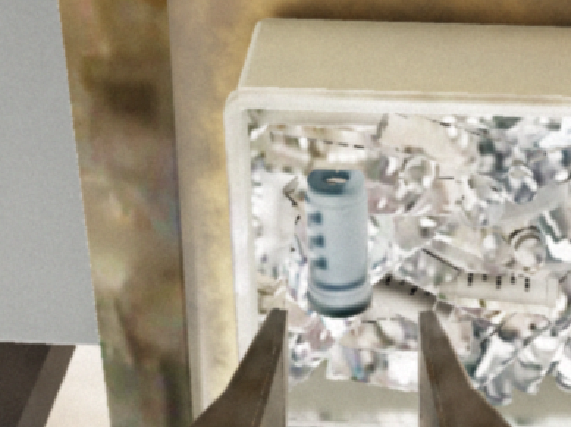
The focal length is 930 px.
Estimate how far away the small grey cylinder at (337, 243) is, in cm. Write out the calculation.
Real span ~ 3.1 cm
Edges: (337, 171), (339, 318)
Span in pixels = sqrt((339 - 337)**2 + (318 - 171)**2) = 147 px
Depth = focal length * real span / span in pixels = 930 * 3.1 / 147 = 19.6 cm
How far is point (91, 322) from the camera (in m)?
0.626
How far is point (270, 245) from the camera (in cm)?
20.6
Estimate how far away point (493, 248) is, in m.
0.202
